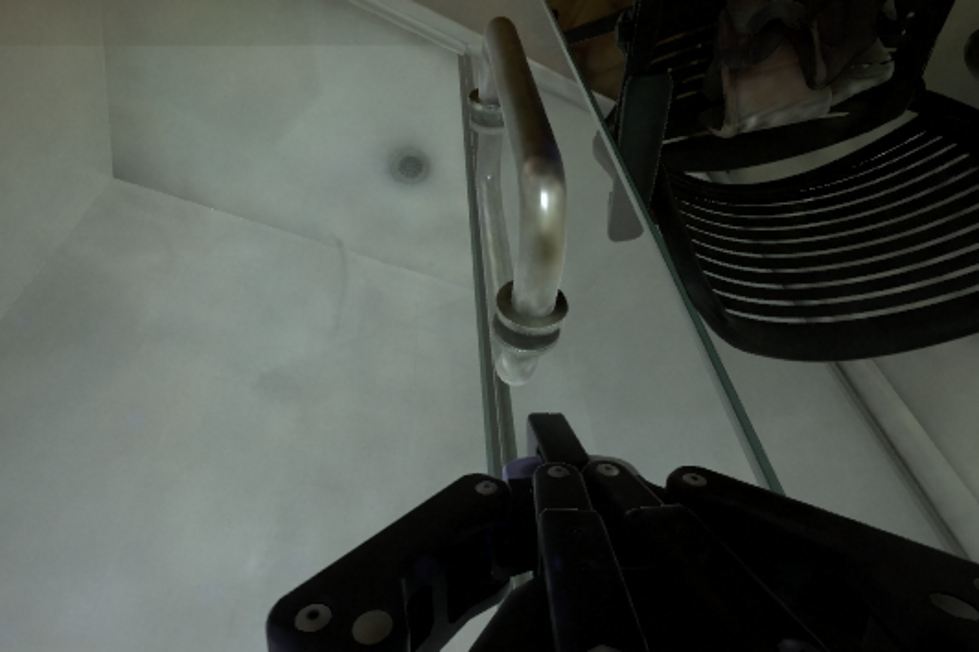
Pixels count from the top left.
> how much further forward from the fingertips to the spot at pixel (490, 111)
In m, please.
0.211 meters
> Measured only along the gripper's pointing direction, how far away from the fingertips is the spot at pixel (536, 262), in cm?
3.5 centimeters
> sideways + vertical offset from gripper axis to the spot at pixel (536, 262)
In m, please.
right 0.002 meters, up 0.057 meters
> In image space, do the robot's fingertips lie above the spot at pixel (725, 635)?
yes
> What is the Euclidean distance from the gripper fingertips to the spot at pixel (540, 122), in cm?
12.7 centimeters
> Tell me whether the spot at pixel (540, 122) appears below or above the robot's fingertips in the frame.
above
